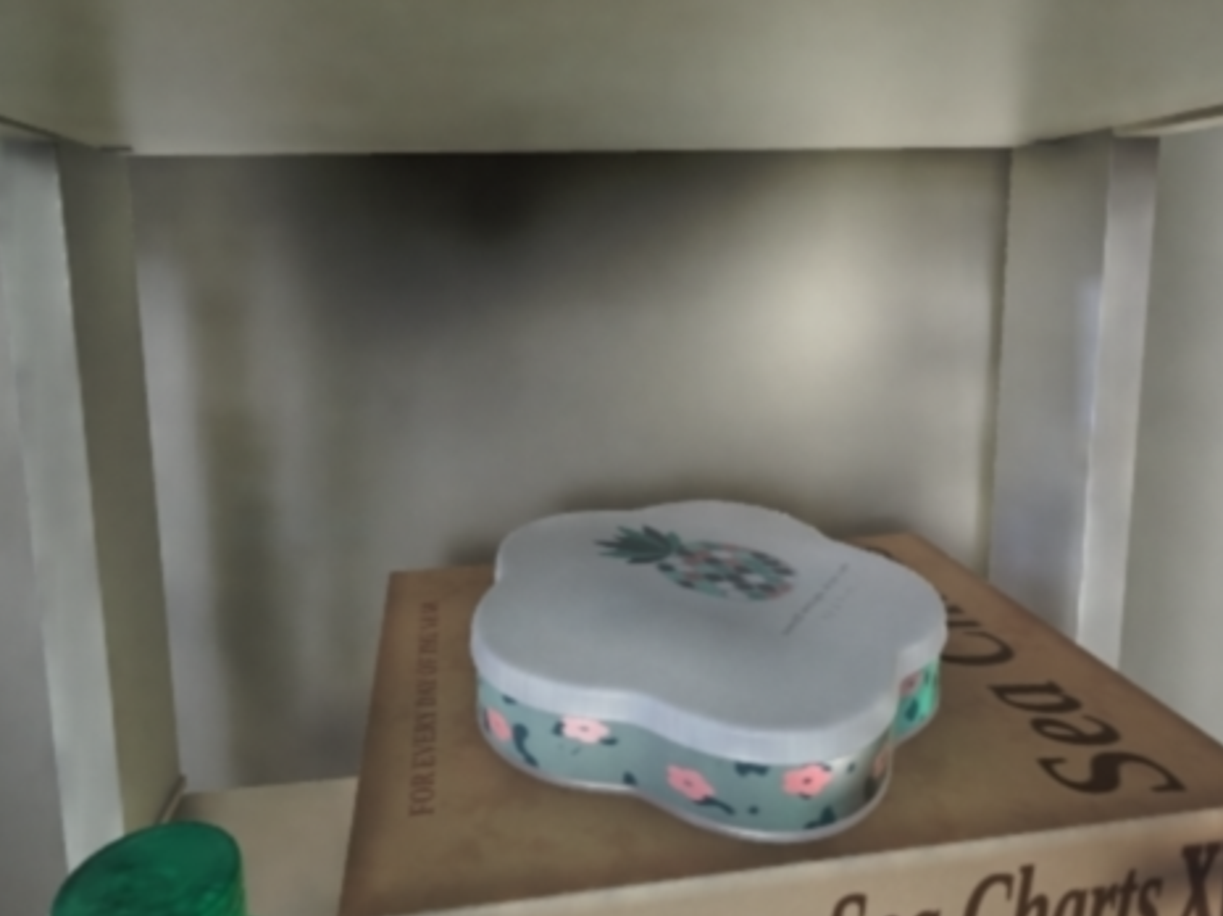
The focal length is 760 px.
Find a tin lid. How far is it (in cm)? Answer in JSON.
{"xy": [779, 622], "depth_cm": 17.7}
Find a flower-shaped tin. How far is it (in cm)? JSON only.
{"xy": [750, 814], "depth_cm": 14.4}
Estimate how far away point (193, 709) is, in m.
0.318
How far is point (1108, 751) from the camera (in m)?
0.167
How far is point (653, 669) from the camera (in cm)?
16.0
